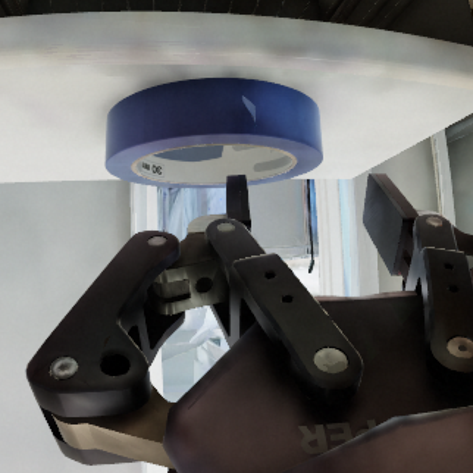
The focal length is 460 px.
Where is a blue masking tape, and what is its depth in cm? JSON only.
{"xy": [152, 127], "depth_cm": 18.3}
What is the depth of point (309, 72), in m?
0.177
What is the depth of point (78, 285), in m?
1.660
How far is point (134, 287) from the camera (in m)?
0.103
